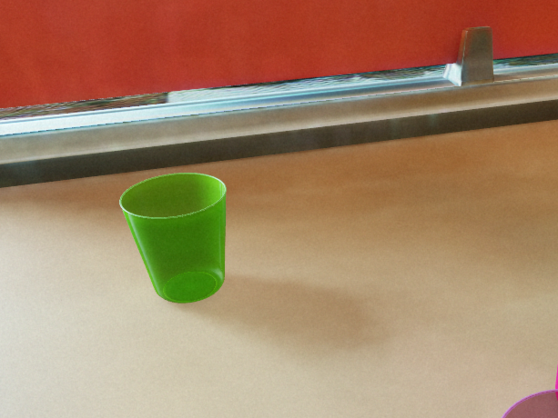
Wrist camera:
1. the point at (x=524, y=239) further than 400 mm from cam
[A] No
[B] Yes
[B] Yes
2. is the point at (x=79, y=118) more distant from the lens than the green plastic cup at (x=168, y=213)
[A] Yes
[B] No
[A] Yes
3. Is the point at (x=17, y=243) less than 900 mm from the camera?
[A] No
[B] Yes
[B] Yes
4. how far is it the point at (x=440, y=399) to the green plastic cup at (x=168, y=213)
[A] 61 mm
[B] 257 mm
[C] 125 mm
[B] 257 mm
